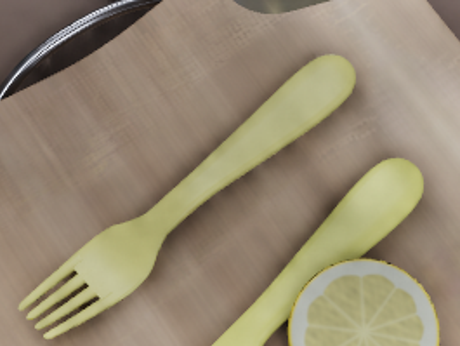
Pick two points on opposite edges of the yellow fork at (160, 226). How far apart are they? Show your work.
Actual size ≈ 16.2 cm
Edges: (35, 328), (354, 68)
Size in pixels = √((354 − 35)² + (328 − 68)²) = 412 px
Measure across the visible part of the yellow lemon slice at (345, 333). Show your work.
Actual size ≈ 5.7 cm
Edges: (288, 333), (439, 333)
Size in pixels = 439 − 288 = 151 px
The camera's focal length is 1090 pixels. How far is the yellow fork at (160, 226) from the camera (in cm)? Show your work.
Depth = focal length × actual size ÷ size in pixels = 1090 × 16.2 ÷ 412 = 42.9 cm
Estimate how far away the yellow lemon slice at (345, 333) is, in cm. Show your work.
Depth = focal length × actual size ÷ size in pixels = 1090 × 5.7 ÷ 151 = 41.1 cm
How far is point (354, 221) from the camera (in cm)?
42.3
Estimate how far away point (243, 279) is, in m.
0.42
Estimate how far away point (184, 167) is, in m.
0.43
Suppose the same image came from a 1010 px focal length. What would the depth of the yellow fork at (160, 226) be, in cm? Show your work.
Depth = focal length × actual size ÷ size in pixels = 1010 × 16.2 ÷ 412 = 39.7 cm
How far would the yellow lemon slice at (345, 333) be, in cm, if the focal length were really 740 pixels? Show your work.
Depth = focal length × actual size ÷ size in pixels = 740 × 5.7 ÷ 151 = 27.9 cm
